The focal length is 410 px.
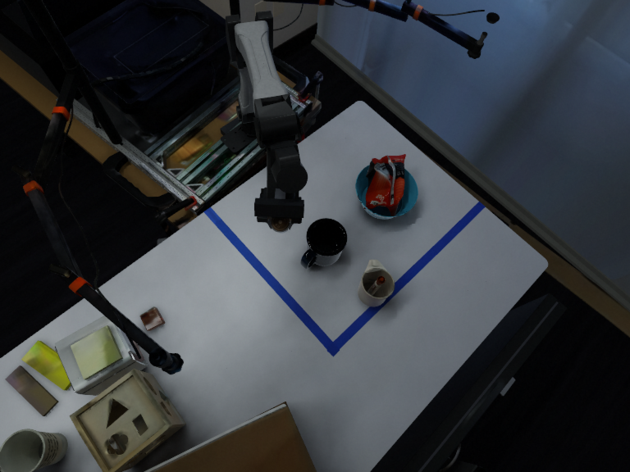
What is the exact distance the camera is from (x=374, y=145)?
1283 millimetres

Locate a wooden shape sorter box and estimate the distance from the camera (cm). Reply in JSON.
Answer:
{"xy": [147, 447], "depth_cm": 81.5}

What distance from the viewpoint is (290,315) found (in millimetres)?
1053

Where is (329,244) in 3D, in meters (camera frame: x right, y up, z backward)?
(0.039, -0.023, -1.124)

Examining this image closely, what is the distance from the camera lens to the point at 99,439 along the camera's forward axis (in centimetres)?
79.6

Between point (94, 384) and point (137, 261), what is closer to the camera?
point (94, 384)

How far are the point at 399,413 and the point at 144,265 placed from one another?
733 mm

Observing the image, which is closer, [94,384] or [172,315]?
[94,384]

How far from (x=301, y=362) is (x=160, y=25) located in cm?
100.7

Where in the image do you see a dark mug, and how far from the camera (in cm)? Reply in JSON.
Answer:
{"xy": [331, 233], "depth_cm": 111.6}

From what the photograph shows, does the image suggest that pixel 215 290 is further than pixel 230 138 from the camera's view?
No

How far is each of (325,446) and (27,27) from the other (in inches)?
53.01

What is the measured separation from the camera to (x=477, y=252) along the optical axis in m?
1.165

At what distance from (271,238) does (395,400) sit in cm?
51.9

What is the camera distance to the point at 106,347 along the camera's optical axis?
84.7cm

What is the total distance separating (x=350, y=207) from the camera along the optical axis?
3.904 ft

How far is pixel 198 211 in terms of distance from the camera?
3.757 feet

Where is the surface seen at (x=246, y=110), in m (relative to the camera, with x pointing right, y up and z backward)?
(-0.180, 0.331, -1.088)

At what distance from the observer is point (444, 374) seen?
1026mm

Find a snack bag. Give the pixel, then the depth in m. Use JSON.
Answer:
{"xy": [378, 188], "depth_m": 1.132}
